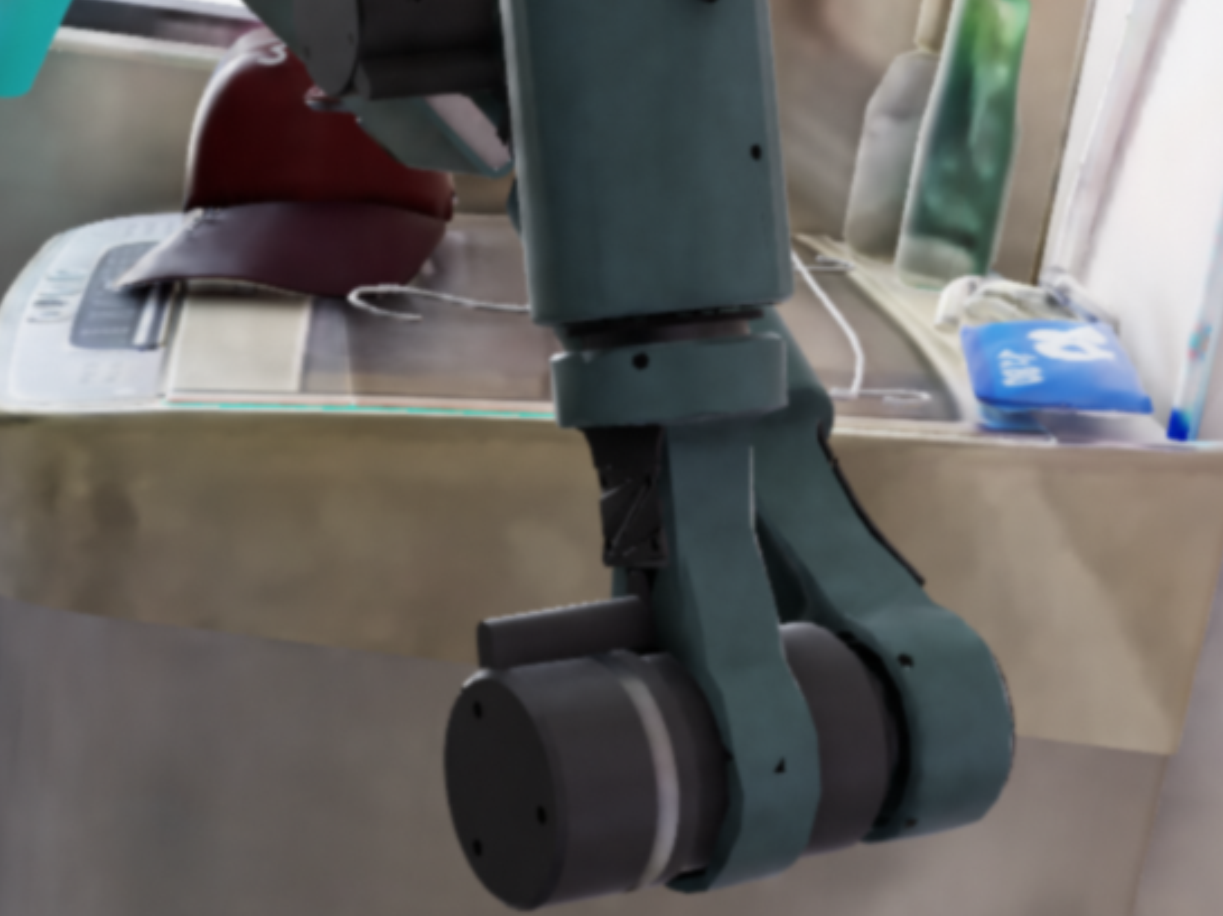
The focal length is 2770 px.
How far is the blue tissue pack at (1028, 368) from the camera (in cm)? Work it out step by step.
Real size ≈ 6.5 cm
Opposite edges: (967, 368), (1135, 368)
Apparent size = 1135 - 967 = 168 px
Distance = focal length · real size / apparent size = 2770 · 6.5 / 168 = 107.2 cm
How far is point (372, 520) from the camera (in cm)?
105.8
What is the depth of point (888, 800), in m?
0.736
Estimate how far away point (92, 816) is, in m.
1.096
